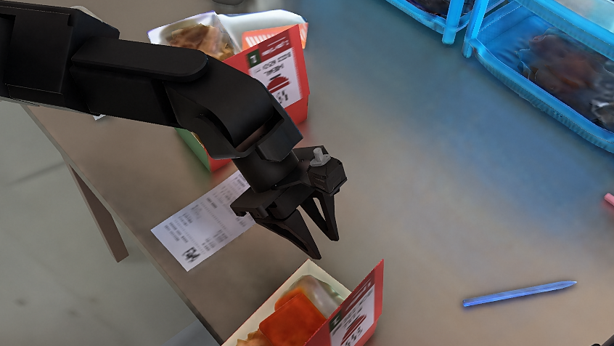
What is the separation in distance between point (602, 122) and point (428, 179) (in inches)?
10.26

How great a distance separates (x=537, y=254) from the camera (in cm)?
77.1

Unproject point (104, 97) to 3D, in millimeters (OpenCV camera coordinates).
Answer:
(-217, -80, 667)

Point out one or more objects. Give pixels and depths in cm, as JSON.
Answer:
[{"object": "blue rack", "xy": [518, 19], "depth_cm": 101.5}]

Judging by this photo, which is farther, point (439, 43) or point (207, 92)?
point (439, 43)

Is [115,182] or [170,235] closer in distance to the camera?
[170,235]

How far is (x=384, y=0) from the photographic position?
1059 millimetres

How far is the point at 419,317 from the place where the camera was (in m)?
0.72

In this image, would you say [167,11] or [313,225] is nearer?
[313,225]

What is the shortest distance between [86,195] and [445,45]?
895 mm

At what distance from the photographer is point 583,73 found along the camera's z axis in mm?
899

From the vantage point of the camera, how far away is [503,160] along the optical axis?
2.815ft

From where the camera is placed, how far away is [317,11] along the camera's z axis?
104.0 centimetres

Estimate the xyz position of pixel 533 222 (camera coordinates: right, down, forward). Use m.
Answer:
(0.289, 0.063, 0.799)

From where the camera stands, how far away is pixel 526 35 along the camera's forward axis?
100.0 cm

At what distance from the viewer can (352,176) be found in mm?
838

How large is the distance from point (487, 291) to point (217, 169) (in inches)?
14.95

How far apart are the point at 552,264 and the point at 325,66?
43.6 cm
